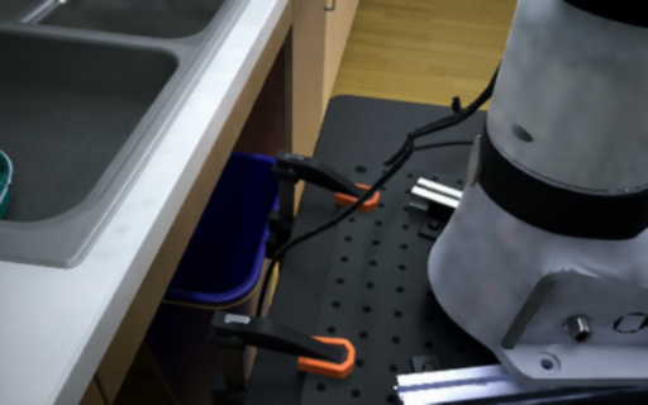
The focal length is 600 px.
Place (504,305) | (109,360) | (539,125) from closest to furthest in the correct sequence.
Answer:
(539,125)
(504,305)
(109,360)

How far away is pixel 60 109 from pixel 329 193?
0.51m

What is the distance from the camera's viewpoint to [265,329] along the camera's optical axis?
1.403 feet

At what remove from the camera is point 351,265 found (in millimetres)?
519

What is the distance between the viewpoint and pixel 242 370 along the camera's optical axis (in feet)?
1.53

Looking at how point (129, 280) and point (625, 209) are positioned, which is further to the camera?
point (129, 280)

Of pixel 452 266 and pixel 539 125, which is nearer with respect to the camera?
pixel 539 125

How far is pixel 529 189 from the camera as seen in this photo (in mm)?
348

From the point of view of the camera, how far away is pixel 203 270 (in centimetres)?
141.1

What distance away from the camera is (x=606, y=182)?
12.91 inches

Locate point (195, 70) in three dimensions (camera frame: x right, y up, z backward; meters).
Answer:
(-0.164, 0.169, -0.762)

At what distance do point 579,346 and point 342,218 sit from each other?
20.2 centimetres

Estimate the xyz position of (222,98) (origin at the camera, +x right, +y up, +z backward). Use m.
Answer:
(-0.124, 0.127, -0.725)

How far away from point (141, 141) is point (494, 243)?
414mm

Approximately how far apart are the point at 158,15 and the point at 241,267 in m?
0.59

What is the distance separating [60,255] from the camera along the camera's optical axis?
20.46 inches

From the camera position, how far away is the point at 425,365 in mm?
437
